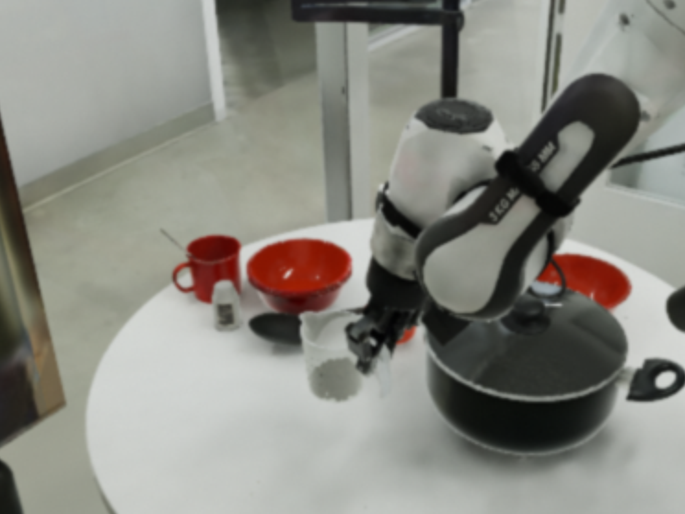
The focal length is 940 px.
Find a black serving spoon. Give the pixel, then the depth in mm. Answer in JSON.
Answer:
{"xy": [277, 327], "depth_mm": 1388}

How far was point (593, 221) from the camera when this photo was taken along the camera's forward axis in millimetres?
2750

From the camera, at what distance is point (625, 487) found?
111.1 cm

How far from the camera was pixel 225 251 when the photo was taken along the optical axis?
151.6 centimetres

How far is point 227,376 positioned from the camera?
131.6 cm

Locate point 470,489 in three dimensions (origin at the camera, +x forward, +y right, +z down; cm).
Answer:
(111.5, 15.0, 27.3)

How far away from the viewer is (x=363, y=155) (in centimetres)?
197.4

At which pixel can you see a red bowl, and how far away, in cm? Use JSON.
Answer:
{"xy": [308, 269], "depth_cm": 151.4}

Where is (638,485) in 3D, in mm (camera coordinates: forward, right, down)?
(1113, 345, 267)

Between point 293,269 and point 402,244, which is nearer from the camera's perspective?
point 402,244

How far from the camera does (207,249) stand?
1.513m

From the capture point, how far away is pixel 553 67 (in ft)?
8.747

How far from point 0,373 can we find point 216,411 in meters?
0.422

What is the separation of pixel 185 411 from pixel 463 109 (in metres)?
0.603

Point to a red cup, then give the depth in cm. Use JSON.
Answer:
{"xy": [214, 269], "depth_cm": 144.4}

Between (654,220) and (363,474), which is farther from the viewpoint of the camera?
(654,220)

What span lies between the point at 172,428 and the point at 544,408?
476 mm

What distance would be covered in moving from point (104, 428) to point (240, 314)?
28.4 cm

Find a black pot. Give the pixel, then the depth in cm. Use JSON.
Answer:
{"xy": [595, 408], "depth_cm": 110.9}

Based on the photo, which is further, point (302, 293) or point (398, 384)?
point (302, 293)

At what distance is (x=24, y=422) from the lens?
909 mm
